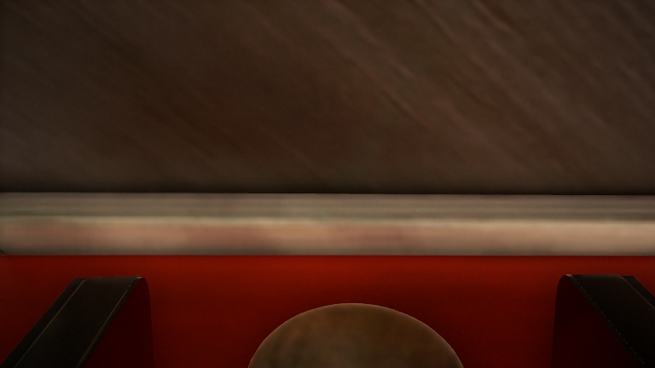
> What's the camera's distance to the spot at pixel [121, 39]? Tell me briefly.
118 millimeters or so.
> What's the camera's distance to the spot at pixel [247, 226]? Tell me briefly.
124 millimeters or so.
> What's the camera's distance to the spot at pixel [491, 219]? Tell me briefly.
125 millimeters or so.
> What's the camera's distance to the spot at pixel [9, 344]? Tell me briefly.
108 millimeters or so.
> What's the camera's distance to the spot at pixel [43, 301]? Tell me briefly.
116 millimeters or so.
